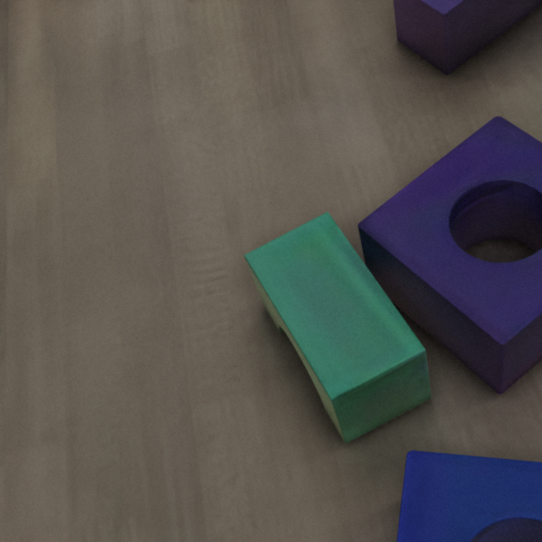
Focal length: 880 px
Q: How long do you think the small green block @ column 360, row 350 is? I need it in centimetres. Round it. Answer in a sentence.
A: The longest side of the small green block @ column 360, row 350 is approximately 8 cm.
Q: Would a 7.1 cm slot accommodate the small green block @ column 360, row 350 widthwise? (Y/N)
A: Y
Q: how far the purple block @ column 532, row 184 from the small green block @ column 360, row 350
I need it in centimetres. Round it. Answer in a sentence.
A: In the real scene, the purple block @ column 532, row 184 and the small green block @ column 360, row 350 are separated by 9 cm, point to point.
